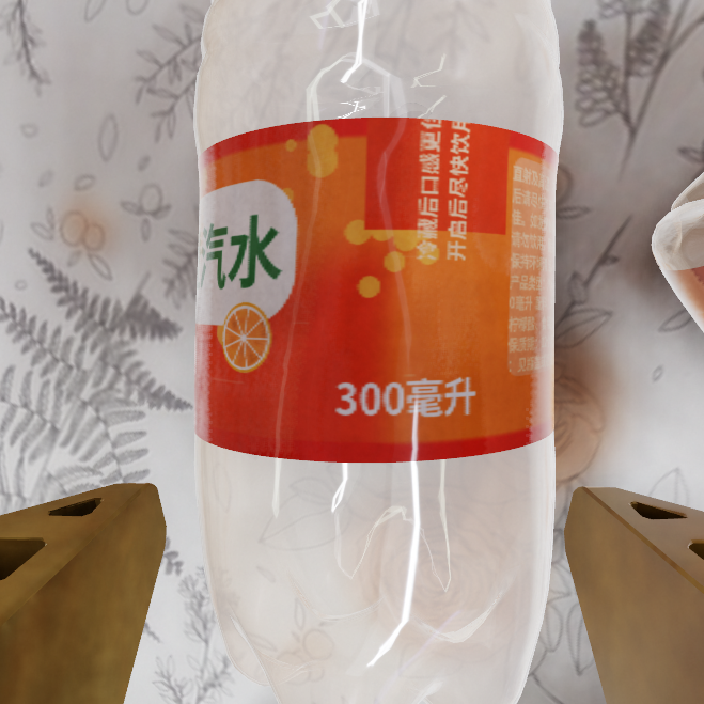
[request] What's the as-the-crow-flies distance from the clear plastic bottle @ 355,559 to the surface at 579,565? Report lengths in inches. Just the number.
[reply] 1.7
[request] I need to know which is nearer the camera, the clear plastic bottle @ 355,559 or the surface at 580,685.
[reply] clear plastic bottle @ 355,559
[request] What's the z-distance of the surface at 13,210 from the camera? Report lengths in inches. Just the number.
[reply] 5.9
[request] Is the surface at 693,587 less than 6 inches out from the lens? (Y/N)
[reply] Y
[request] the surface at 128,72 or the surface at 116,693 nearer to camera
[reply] surface at 116,693
